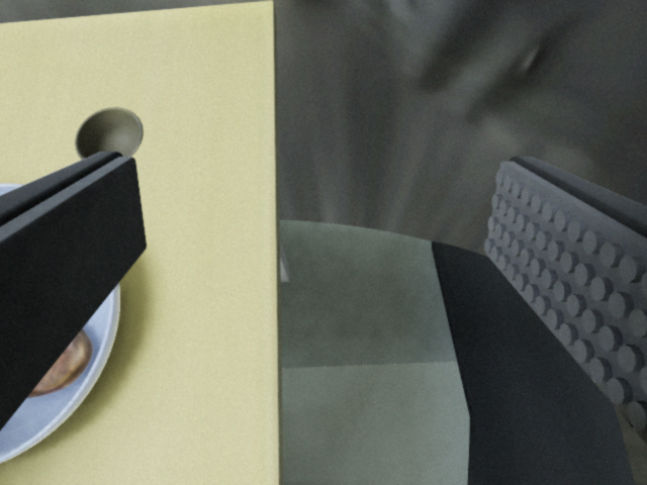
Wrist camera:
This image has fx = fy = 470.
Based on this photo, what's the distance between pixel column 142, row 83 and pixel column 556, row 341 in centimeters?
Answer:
98.8 cm
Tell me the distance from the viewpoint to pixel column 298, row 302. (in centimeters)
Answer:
111.2 cm
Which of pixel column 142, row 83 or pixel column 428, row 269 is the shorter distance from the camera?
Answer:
pixel column 142, row 83
